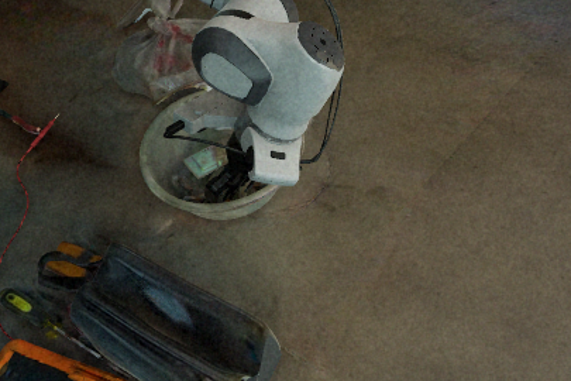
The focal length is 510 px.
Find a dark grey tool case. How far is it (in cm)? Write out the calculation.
Pixel: (234, 357)
Opposite edges: (126, 371), (178, 275)
Span in pixels = sqrt((178 - 126)^2 + (371 - 275)^2) = 109 px
Real span: about 12.6 cm
Distance from the camera = focal length * real span / span in pixels = 510 * 12.6 / 109 = 59.0 cm
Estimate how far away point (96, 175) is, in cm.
92.2
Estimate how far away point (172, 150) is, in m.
0.909
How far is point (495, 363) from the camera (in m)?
0.654
